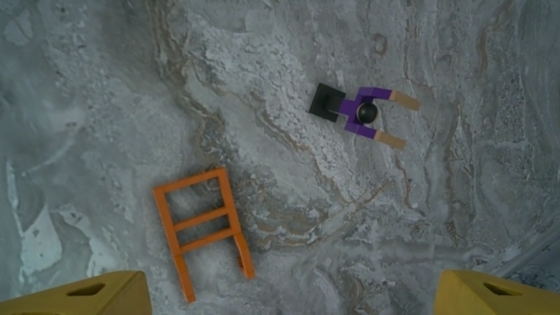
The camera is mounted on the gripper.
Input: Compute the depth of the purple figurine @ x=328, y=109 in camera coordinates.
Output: 28.6 cm
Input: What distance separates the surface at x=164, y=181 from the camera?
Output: 26.9 cm
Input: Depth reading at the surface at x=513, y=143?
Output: 37.8 cm
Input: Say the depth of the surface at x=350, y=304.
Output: 34.7 cm
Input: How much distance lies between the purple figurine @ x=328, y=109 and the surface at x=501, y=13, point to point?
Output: 16.2 cm
